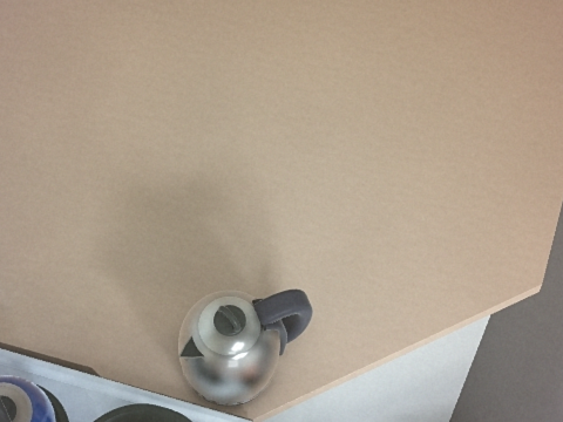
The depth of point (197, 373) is 3.33 m.
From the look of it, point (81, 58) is 3.68 m from the camera.
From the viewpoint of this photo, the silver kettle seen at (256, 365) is 3.30 m away.
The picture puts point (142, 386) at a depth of 3.45 m.
